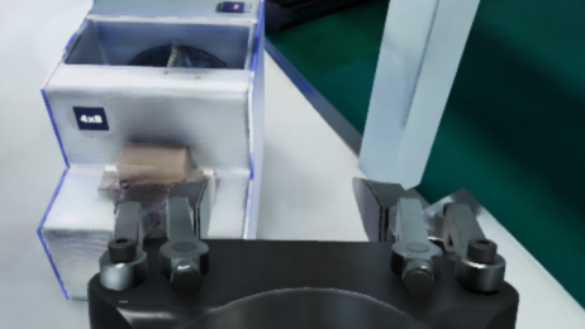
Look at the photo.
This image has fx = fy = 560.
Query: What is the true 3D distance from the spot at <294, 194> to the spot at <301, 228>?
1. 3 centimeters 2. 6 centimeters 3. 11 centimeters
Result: 1
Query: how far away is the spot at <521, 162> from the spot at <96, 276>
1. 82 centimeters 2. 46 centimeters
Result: 2
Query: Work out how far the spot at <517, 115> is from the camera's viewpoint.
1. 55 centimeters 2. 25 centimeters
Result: 1
